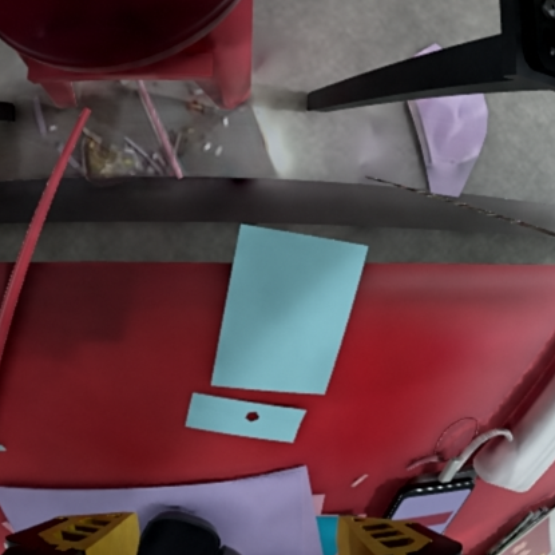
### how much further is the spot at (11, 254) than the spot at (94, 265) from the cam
65.3 cm

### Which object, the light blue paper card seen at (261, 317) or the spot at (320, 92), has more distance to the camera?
the spot at (320, 92)

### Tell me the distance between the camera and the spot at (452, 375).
24.2 cm

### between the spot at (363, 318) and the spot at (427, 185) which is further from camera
the spot at (427, 185)

